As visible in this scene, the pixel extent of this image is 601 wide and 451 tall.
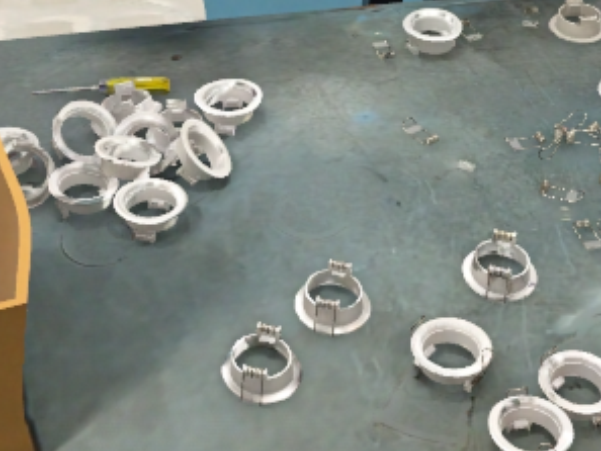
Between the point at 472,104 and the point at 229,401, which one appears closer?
the point at 229,401

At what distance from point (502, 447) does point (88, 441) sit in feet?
0.98

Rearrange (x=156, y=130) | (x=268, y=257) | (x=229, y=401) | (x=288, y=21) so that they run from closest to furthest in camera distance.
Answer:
(x=229, y=401) < (x=268, y=257) < (x=156, y=130) < (x=288, y=21)

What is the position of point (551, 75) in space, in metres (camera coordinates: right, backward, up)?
(0.255, -1.363, 0.152)

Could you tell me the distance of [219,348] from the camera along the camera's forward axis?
1.06 m

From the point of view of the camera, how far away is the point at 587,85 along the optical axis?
53.17 inches

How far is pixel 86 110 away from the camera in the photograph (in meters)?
1.24

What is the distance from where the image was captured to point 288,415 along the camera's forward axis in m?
1.01

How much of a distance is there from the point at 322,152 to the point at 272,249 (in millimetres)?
145

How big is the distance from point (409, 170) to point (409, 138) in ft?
0.17

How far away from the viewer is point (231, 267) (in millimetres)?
1130

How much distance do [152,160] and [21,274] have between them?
1.027 feet

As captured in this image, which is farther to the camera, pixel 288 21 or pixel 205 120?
pixel 288 21

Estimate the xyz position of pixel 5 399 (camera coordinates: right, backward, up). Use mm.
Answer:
(-198, -909, -116)

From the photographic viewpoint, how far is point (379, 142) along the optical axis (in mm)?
1269

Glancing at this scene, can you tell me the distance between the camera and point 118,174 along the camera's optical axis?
1.17 meters

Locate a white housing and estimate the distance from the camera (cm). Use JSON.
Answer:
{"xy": [521, 284], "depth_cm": 110.9}

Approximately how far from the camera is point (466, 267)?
44.55 inches
